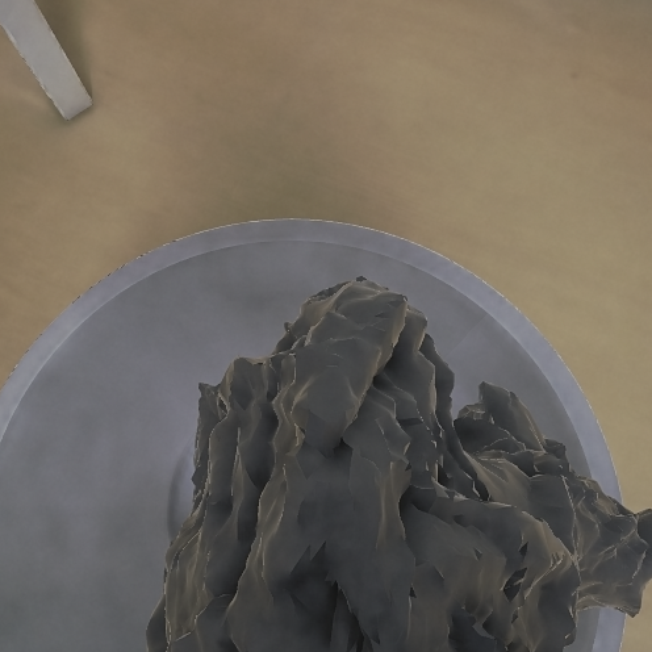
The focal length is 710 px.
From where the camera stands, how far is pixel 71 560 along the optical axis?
1.016ft

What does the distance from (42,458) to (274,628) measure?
9.43 inches

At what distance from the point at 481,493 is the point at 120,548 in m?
0.320

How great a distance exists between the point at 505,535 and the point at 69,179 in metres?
0.514

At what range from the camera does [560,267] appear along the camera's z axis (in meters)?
0.513

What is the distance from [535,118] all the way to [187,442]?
34.9 centimetres

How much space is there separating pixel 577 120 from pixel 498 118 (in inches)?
2.31

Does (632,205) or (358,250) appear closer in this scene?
(358,250)

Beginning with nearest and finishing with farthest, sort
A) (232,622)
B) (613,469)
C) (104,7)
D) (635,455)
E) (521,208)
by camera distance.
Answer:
(232,622) → (613,469) → (635,455) → (521,208) → (104,7)

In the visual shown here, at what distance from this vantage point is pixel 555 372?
250 mm

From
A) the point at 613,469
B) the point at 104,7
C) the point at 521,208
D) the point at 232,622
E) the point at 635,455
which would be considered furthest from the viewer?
the point at 104,7

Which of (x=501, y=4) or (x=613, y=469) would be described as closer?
(x=613, y=469)

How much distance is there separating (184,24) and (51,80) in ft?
0.405

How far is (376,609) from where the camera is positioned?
0.062m

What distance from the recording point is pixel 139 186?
528mm

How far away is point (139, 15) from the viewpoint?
562mm

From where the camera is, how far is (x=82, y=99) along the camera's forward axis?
529 millimetres

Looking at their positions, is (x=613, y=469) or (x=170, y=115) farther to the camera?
(x=170, y=115)

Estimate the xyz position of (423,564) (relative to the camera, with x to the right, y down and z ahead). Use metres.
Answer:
(0.009, 0.022, 0.067)

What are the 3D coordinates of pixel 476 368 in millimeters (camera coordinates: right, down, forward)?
(64, 18, 303)

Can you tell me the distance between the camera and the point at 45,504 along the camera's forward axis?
0.287 m

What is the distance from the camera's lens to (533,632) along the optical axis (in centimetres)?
8.7

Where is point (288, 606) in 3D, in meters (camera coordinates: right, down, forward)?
(-0.003, 0.026, 0.065)
